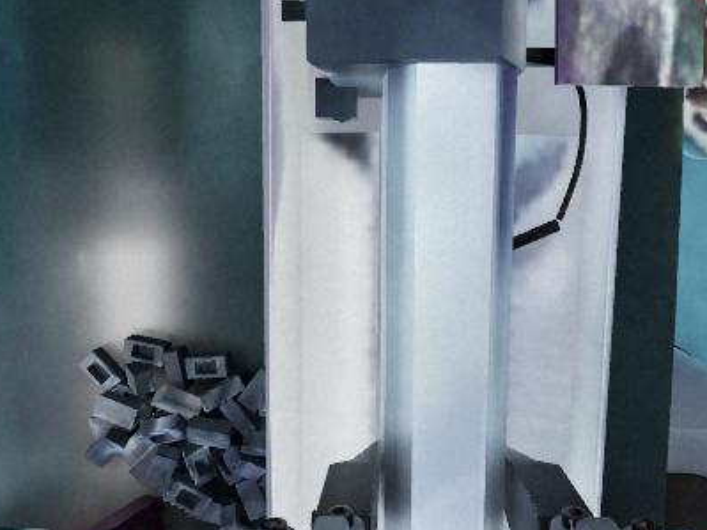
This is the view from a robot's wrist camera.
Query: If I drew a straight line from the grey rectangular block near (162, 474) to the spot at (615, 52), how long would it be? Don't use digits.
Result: Two hundred fifty-three millimetres.
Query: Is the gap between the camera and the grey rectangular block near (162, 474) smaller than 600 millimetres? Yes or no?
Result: Yes.
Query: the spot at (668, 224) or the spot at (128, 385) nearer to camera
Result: The spot at (668, 224).
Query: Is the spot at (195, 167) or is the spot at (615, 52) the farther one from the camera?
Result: The spot at (195, 167).
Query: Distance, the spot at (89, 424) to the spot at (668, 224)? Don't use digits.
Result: Two hundred ninety-three millimetres.
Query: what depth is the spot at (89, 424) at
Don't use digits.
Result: Two hundred eighty-nine millimetres.
